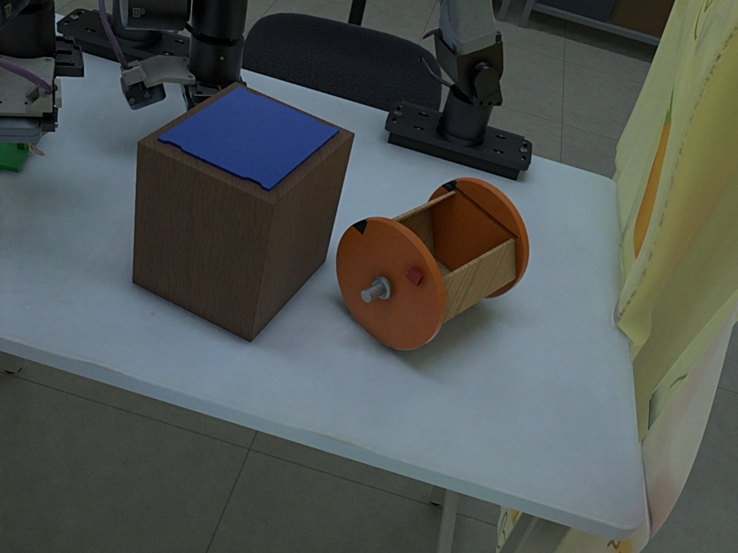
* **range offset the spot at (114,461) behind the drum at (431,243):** 60.7 centimetres
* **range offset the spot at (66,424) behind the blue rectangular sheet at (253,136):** 80.6 centimetres
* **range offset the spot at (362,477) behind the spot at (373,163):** 53.2 centimetres
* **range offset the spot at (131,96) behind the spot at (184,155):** 18.8 centimetres
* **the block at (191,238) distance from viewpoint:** 71.2 centimetres
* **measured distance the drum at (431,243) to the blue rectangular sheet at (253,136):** 24.9 centimetres
